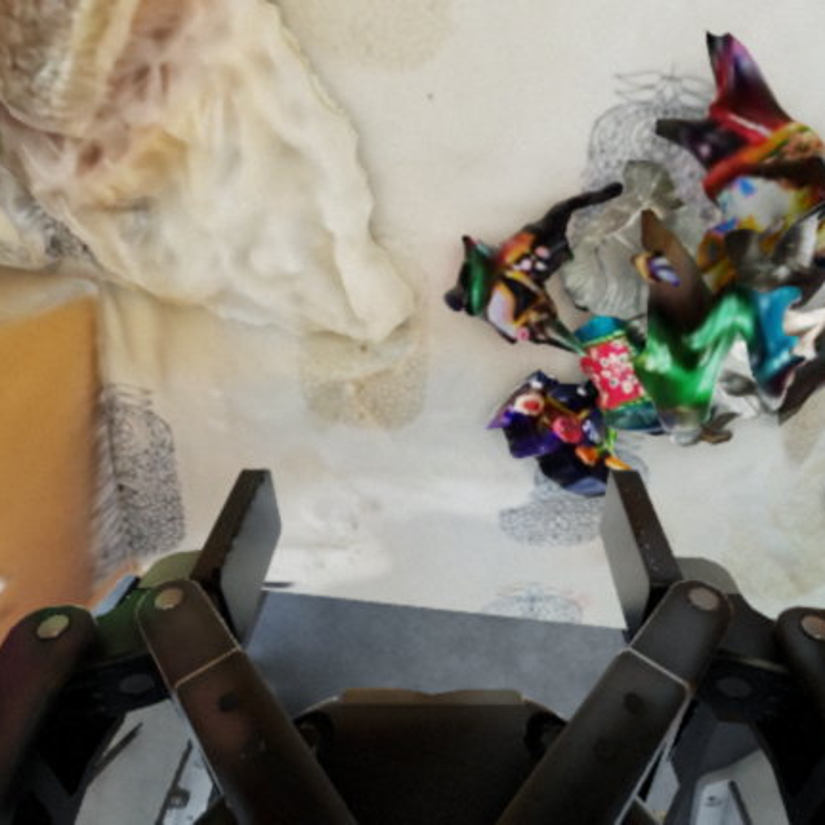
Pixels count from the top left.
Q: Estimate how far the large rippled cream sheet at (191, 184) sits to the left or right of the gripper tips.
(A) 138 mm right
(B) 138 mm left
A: B
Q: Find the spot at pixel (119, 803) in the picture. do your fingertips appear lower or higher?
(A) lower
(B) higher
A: B
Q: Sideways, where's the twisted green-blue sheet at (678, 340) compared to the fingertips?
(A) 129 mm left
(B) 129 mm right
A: B
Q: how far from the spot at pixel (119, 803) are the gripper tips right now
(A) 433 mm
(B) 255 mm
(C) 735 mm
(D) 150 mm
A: A
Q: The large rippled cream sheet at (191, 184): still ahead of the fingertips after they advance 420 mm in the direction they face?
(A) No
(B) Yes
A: A
